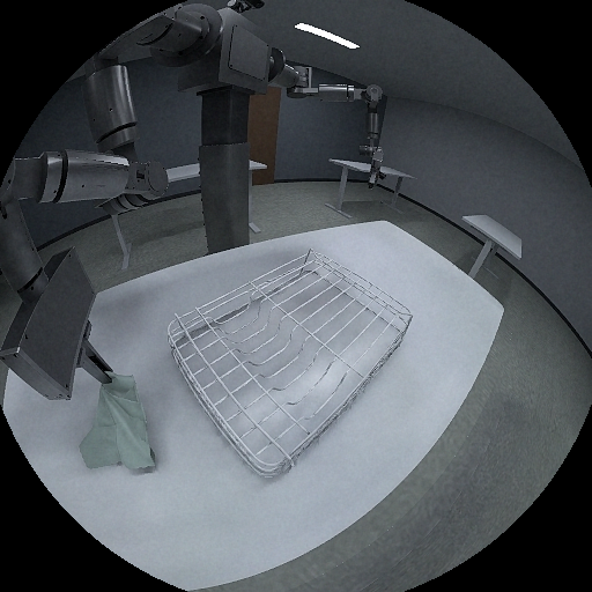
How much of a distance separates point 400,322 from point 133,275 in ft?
6.943

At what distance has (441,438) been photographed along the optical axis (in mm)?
860

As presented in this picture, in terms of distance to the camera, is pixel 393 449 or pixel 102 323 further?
pixel 102 323

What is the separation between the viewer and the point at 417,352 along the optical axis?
0.412 m

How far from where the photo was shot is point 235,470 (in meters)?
0.230

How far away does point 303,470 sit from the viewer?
24.1cm

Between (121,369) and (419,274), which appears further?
(419,274)

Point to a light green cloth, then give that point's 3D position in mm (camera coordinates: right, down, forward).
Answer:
[123,407], at (-265, 171, 227)

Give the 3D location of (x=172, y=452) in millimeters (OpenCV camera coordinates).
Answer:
(-185, 235, 228)

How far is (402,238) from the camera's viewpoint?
2.750 ft

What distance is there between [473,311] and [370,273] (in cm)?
37.8

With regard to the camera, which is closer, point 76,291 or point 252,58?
point 76,291

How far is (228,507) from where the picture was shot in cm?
18.5

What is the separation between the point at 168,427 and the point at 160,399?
5.2cm

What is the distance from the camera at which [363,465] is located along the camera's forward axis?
24.6 cm

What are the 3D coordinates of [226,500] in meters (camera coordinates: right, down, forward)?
(-0.096, 0.280, 0.192)

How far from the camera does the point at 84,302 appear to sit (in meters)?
0.187
